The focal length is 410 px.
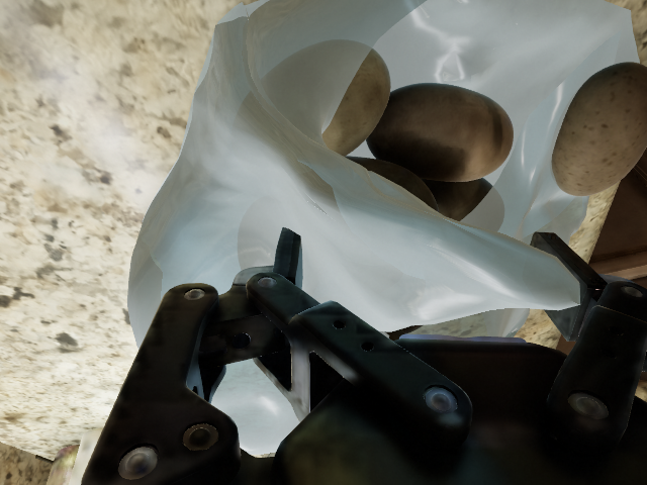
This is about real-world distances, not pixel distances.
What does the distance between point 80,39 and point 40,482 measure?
22.41 inches

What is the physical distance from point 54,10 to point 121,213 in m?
0.112

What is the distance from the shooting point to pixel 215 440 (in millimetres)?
69

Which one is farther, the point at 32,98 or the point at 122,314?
the point at 122,314

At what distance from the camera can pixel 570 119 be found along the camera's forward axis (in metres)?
0.205

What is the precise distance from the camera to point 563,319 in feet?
0.433

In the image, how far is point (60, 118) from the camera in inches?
7.89

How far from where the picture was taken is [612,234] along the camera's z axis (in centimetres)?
83.3

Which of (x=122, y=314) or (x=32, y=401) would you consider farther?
(x=32, y=401)

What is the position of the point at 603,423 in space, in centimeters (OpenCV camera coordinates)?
(4.6, 3.0, 6.8)

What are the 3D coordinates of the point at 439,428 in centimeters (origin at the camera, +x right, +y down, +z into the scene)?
(1.9, 3.0, 6.7)

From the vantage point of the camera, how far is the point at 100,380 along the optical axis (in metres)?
0.395

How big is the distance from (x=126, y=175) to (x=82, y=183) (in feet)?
0.083

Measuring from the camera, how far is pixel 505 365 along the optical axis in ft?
0.293

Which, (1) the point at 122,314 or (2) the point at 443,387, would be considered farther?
(1) the point at 122,314

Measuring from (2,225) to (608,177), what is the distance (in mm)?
339

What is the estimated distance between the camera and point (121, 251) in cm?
27.1
